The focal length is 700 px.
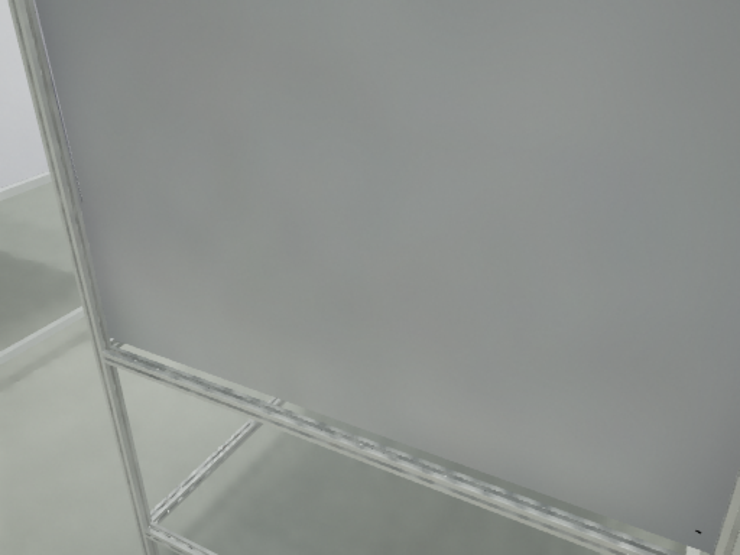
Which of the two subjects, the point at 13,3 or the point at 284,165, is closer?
the point at 284,165

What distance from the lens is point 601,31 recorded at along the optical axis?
0.79m

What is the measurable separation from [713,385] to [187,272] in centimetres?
91.4

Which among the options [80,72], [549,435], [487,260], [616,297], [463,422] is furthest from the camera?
[80,72]

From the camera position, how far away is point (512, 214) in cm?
94.3

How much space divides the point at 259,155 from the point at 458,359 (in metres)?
0.46

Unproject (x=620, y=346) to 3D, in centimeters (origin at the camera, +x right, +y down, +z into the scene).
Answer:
(34.1, 9.3, 94.6)

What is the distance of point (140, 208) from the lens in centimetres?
131.7

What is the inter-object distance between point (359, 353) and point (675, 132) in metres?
0.62

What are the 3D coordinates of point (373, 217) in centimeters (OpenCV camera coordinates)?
(0.5, -9.1, 105.9)

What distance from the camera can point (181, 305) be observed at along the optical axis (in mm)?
1380

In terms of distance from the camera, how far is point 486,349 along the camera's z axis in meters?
1.06

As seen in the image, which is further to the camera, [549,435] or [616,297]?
[549,435]

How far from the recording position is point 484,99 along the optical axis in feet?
2.93

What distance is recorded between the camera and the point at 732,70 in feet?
2.44

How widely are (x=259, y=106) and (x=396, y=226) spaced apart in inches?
11.21

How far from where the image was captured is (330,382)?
1262mm

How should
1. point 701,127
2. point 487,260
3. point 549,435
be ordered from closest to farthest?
point 701,127 < point 487,260 < point 549,435

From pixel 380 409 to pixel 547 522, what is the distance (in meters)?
0.33

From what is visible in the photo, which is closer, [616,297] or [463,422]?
[616,297]

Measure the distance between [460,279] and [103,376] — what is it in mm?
947

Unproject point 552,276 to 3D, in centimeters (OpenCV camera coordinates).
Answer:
(25.0, -0.1, 95.3)

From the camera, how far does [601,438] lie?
102.5cm
